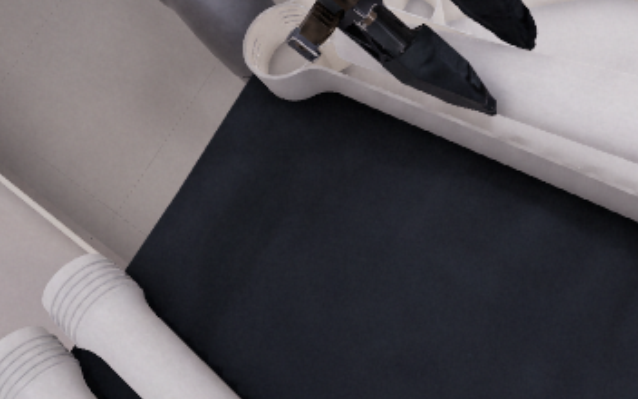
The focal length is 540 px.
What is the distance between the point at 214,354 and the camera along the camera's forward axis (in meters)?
0.37

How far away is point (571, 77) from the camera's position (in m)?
0.22

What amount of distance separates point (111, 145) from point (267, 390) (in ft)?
3.94

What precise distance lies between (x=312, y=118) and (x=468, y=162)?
0.12 meters

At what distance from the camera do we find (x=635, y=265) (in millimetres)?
307

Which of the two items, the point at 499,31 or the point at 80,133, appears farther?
the point at 80,133

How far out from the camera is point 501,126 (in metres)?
0.35

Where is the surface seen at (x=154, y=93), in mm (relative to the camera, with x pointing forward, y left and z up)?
(1415, 426, 277)

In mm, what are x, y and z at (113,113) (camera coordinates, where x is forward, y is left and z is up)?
(1439, 542, 228)

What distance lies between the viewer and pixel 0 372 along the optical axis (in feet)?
1.17

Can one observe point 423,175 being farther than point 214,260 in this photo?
No

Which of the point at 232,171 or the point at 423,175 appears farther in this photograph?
the point at 232,171

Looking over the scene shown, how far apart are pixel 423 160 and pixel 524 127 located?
0.07 meters

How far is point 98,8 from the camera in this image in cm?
155.4

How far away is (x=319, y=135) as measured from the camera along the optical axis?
390mm

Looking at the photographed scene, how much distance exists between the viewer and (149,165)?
1.36 meters

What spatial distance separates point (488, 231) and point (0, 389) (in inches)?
12.70

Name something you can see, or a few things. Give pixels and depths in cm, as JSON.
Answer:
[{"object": "white table leg", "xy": [28, 369], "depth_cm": 35.7}]
